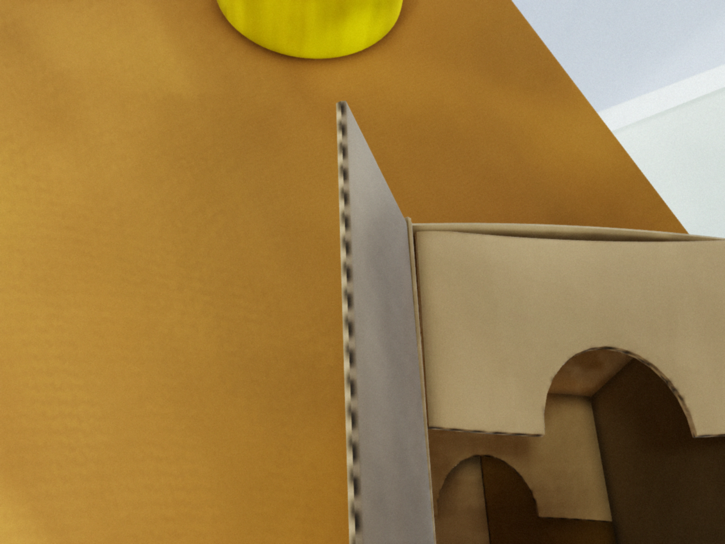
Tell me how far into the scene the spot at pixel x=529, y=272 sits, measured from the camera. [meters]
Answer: Approximately 0.231 meters
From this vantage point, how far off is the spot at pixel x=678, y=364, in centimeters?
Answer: Approximately 22.2 centimeters
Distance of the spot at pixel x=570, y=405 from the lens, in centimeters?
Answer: Approximately 35.6 centimeters
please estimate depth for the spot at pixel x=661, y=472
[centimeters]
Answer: Approximately 29.6 centimeters
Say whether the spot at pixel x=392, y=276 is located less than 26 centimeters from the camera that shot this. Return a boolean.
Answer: True
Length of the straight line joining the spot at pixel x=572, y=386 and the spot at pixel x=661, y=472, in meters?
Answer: Approximately 0.062 meters
